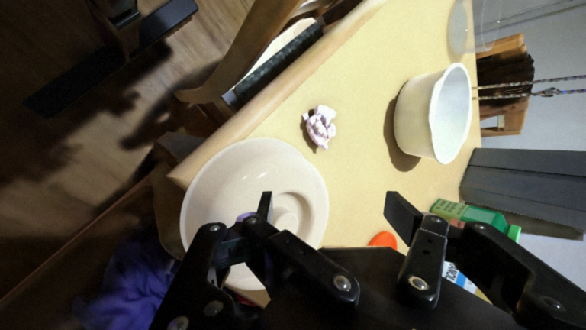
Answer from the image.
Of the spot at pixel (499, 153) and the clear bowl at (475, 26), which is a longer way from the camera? The spot at pixel (499, 153).
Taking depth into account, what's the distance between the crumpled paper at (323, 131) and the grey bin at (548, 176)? 0.852 m.
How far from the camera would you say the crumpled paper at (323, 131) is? 0.300 m.
